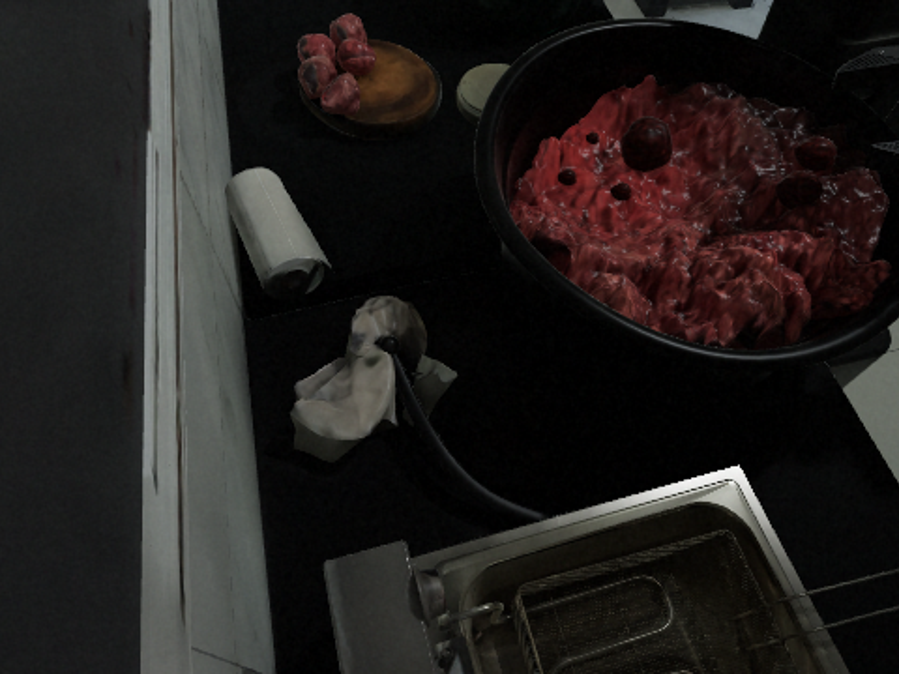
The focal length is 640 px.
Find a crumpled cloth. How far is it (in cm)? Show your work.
Location: (319, 414)
Edges: (305, 453), (420, 316)
Apparent span = √((420 - 305)² + (453 - 316)²) = 179 px
True span ≈ 23.4 cm
Distance from the camera = focal length × true span / apparent span = 640 × 23.4 / 179 = 83.7 cm
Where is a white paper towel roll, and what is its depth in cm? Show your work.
Location: (268, 210)
Edges: (243, 170), (305, 293)
Apparent span = √((305 - 243)² + (293 - 170)²) = 138 px
True span ≈ 20.5 cm
Distance from the camera = focal length × true span / apparent span = 640 × 20.5 / 138 = 95.1 cm
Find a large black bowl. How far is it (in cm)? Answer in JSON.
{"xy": [652, 375], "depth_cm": 77.1}
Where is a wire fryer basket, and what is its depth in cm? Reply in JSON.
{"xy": [523, 590], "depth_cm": 63.6}
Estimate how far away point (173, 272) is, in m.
0.538
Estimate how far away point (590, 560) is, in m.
0.686
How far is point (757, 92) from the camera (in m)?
0.924
